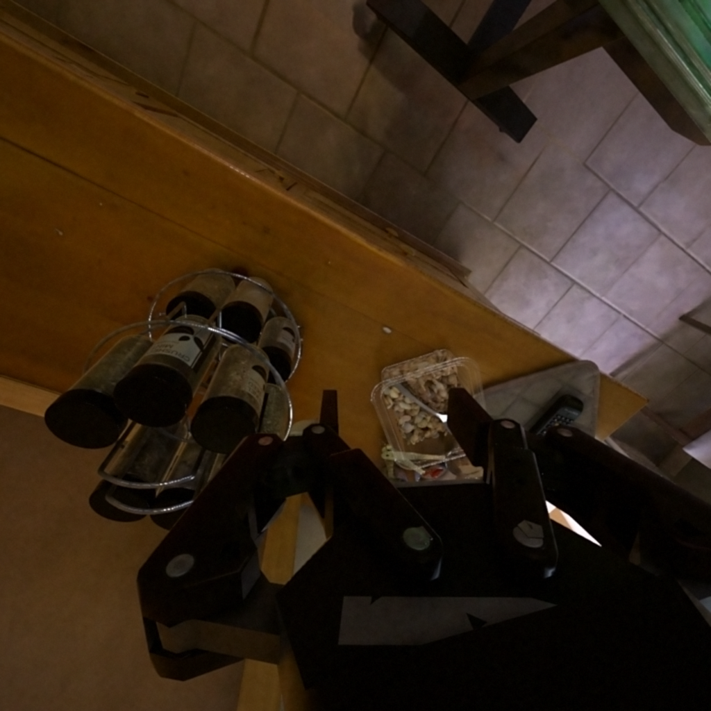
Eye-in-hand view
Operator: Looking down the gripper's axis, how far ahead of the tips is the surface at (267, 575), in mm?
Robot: 182 mm
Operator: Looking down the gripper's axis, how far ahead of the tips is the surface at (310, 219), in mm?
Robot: 264 mm
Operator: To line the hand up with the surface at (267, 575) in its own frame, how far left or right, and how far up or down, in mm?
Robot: left by 123 mm; down by 339 mm
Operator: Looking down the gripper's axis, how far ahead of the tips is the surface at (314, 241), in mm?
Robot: 269 mm
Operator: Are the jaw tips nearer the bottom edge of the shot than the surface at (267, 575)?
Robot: no
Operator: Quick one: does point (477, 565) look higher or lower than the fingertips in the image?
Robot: lower
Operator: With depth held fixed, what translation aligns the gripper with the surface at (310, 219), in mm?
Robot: left by 53 mm; up by 105 mm
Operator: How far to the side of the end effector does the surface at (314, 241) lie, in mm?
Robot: left by 50 mm
